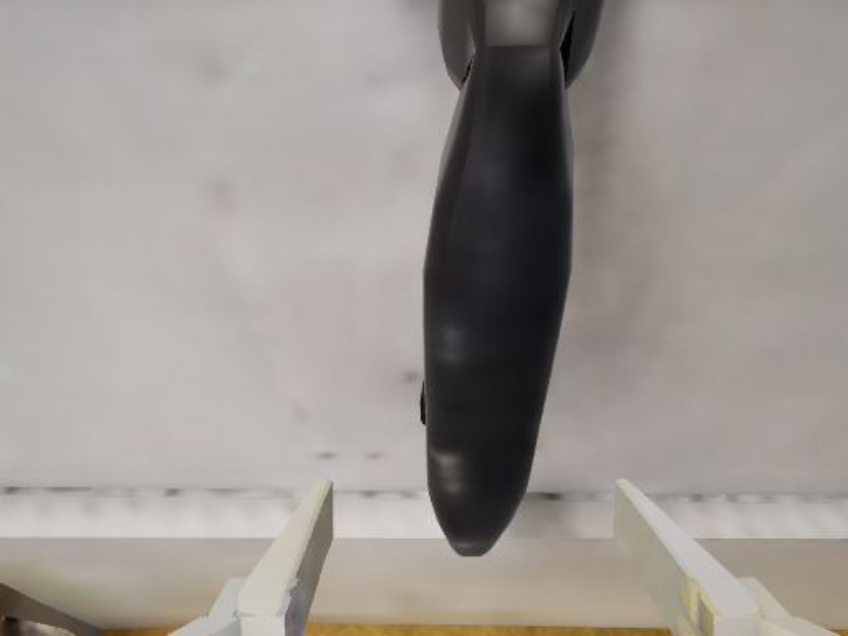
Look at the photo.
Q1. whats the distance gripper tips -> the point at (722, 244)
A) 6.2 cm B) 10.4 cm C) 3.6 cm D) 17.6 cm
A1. B)

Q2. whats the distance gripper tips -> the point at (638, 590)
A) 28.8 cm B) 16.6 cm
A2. A)

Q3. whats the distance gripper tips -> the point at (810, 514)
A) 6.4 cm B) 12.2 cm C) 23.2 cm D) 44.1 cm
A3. C)

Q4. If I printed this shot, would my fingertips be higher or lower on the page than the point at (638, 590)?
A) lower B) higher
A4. B)

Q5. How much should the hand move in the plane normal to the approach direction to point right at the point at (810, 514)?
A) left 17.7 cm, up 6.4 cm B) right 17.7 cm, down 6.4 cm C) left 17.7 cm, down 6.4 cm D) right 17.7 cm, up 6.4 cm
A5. B)

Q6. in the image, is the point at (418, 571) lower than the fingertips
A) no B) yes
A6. B)

